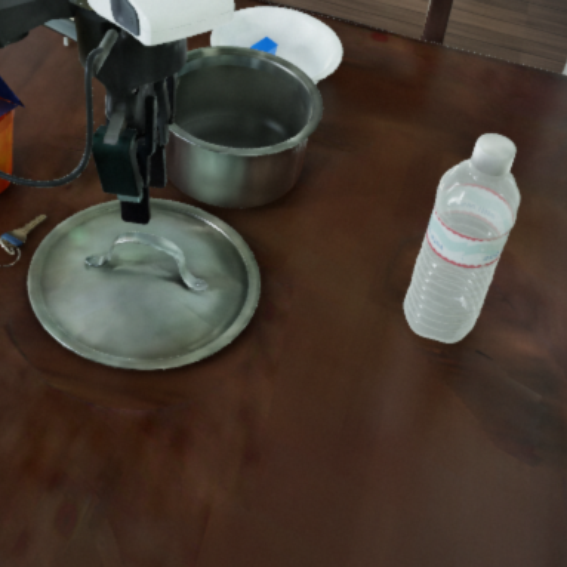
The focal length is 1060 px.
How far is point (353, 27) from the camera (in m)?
1.198
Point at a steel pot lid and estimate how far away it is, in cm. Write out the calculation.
Position in the image: (148, 295)
Endpoints: (28, 284), (260, 284)
Apparent size = 260 - 28 = 232 px
Actual size ≈ 19.1 cm
Distance from the camera = focal length * actual size / apparent size = 1060 * 19.1 / 232 = 87.3 cm
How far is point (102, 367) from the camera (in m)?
0.834
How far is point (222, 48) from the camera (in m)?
1.002
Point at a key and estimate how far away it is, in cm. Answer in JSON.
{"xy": [6, 239], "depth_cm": 90.3}
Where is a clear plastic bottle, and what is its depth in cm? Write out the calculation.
Position in the image: (443, 287)
Endpoints: (423, 240), (497, 264)
Apparent size = sqrt((497 - 423)^2 + (264 - 240)^2) = 78 px
Actual size ≈ 6.1 cm
Distance from the camera = focal length * actual size / apparent size = 1060 * 6.1 / 78 = 82.9 cm
